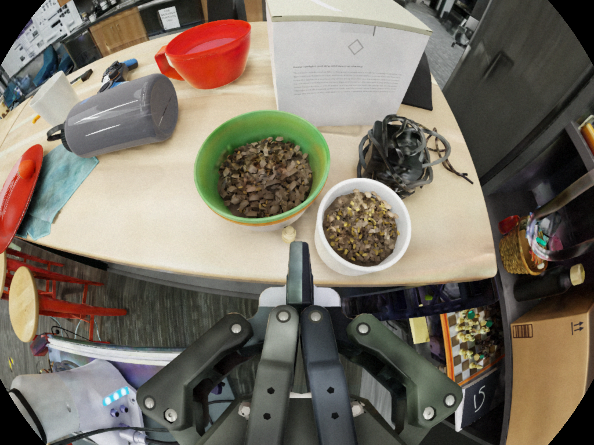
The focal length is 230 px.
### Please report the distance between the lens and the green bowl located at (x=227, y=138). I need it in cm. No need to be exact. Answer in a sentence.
I'd say 22 centimetres.

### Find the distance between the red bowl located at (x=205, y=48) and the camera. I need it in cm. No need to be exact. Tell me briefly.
About 30 centimetres from the camera.

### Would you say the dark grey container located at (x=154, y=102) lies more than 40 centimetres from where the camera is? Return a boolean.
false

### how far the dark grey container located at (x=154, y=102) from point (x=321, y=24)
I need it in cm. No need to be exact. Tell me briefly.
About 21 centimetres.

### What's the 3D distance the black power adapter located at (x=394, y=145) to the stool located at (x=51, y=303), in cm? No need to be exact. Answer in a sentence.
The distance is about 124 centimetres.

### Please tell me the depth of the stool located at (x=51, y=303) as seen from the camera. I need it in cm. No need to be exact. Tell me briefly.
53 centimetres or so.

